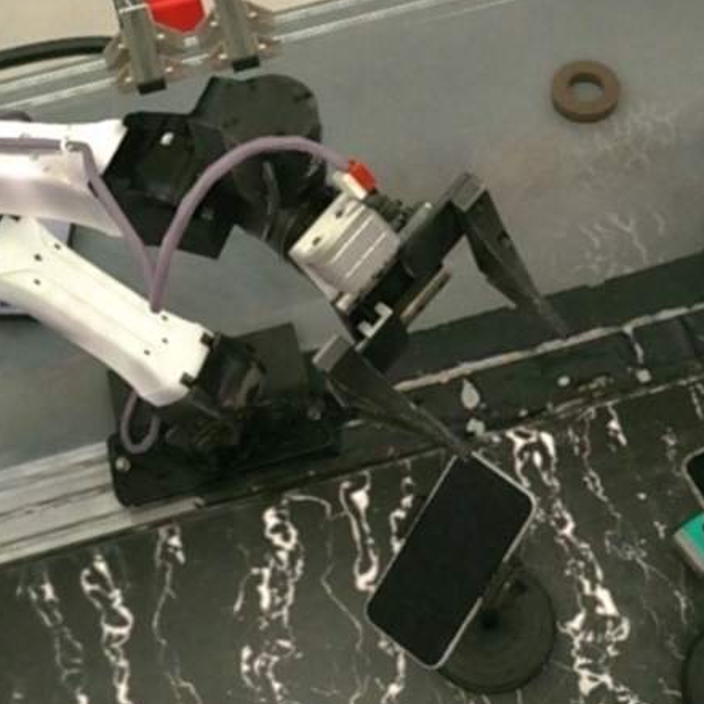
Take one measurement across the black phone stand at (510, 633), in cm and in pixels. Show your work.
Actual span ≈ 10.6 cm
Edge pixels: (473, 694), (541, 585)
Span in pixels = √((541 − 473)² + (694 − 585)²) = 128 px
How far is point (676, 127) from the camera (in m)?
1.42
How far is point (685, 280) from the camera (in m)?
1.32
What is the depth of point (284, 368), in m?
1.26
